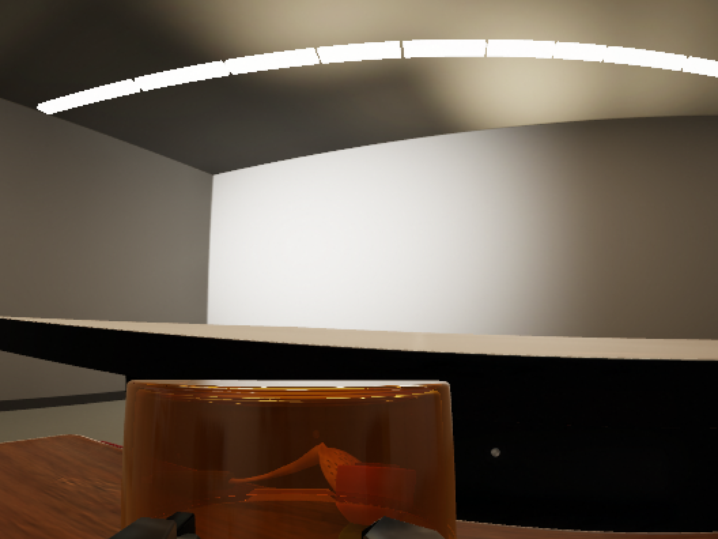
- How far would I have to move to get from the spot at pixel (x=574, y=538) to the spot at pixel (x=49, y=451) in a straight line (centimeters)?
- My estimate is 38.5 centimeters.
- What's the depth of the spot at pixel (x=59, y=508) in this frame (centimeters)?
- Looks like 21.5 centimeters.
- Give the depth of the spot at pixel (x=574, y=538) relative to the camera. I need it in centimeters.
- Close to 21.1 centimeters.
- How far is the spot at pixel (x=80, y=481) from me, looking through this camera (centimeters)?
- It's roughly 26.7 centimeters from the lens.
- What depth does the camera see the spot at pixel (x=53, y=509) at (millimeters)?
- 212 millimeters, roughly.
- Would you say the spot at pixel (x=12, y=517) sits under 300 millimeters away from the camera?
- yep
